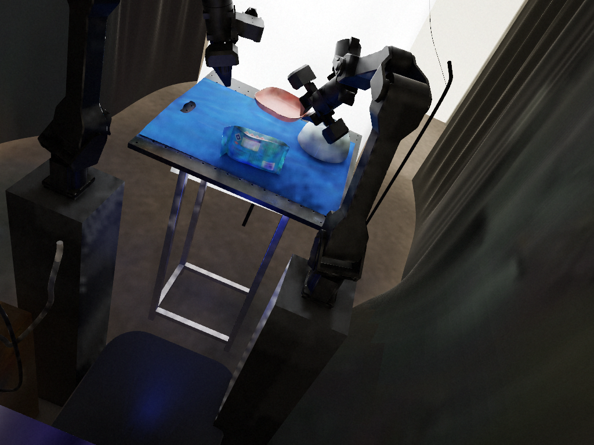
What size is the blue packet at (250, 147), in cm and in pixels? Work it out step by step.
Physical size ≈ 15.1 cm
Edges: (222, 139), (285, 158)
Size in the image = √((285 − 222)² + (158 − 139)²) = 66 px
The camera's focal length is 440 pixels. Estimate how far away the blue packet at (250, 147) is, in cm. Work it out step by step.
Distance from the camera = focal length × physical size / size in the image = 440 × 15.1 / 66 = 100.7 cm
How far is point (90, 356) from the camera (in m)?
1.146
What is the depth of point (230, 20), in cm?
84.2
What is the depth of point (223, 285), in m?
1.666
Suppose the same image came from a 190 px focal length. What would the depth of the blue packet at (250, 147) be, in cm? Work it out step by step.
Distance from the camera = focal length × physical size / size in the image = 190 × 15.1 / 66 = 43.5 cm
